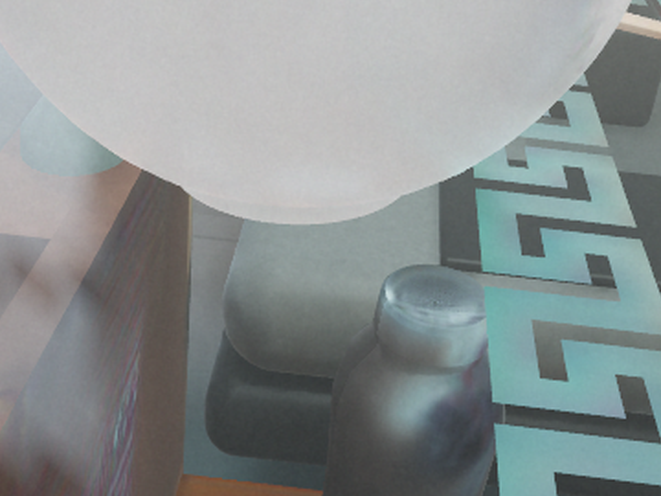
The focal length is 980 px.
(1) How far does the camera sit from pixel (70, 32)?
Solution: 13.4 cm.
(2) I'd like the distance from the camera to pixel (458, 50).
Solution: 13.2 cm.
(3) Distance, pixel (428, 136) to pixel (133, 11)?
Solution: 4.7 cm.
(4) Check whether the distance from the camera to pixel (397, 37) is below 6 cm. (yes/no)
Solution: No.
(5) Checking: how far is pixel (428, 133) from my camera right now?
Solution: 14.5 cm.
